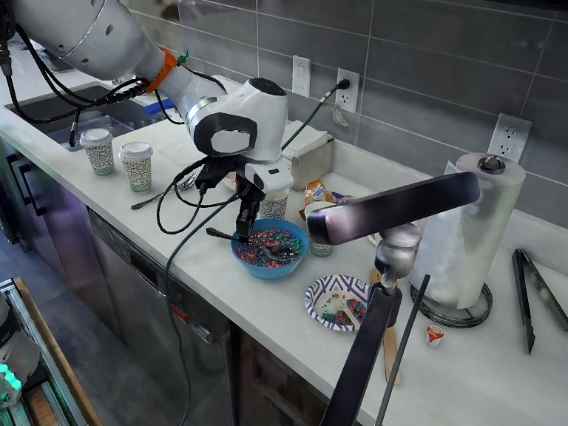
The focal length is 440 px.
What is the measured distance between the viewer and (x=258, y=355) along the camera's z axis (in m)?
1.00

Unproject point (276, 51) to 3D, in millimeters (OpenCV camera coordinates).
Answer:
(-24, -492, 1348)

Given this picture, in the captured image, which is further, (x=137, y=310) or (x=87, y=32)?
(x=137, y=310)

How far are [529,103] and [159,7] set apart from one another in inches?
52.27

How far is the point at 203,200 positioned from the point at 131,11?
1.02m

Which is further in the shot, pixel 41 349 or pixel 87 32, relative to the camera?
pixel 41 349

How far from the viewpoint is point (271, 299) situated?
0.94m

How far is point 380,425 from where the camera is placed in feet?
0.94

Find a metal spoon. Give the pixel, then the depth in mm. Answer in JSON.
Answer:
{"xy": [275, 251], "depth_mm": 1019}

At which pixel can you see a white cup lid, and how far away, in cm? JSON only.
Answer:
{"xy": [129, 153], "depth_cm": 118.4}

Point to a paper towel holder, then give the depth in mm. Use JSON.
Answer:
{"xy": [489, 300], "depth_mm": 929}

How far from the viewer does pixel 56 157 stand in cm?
142.7

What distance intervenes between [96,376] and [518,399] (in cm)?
155.4

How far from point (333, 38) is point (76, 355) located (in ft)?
5.22

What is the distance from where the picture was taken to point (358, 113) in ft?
4.07

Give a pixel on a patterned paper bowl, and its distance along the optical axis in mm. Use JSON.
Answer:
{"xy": [320, 297], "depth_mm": 943}

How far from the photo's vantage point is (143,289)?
1.26 meters

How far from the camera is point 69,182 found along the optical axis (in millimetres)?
1310

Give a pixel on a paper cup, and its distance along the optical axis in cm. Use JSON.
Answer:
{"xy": [138, 171], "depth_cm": 121.7}

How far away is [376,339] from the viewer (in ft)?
1.26

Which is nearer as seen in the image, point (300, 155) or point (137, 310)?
point (300, 155)

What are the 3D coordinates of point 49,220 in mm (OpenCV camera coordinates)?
(-908, 27, 1718)
